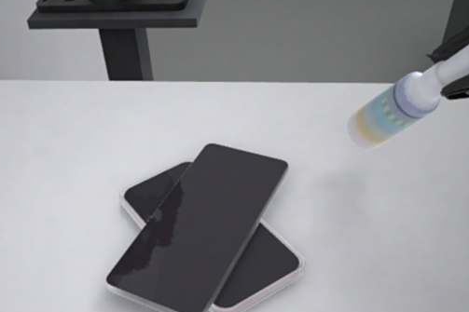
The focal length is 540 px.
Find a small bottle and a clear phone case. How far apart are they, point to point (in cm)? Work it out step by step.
Small bottle: at (406, 107), depth ≈ 36.0 cm
Clear phone case: at (259, 298), depth ≈ 36.4 cm
Offset across the image ≈ 16.0 cm
Depth offset = 36.4 - 36.0 = 0.4 cm
Straight-line distance = √(offset across the image² + depth offset²) = √(16.0² + 0.4²) = 16.0 cm
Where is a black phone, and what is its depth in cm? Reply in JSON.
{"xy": [213, 190], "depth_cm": 42.4}
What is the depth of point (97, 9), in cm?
69.3
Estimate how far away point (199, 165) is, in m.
0.45
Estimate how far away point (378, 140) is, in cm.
40.3
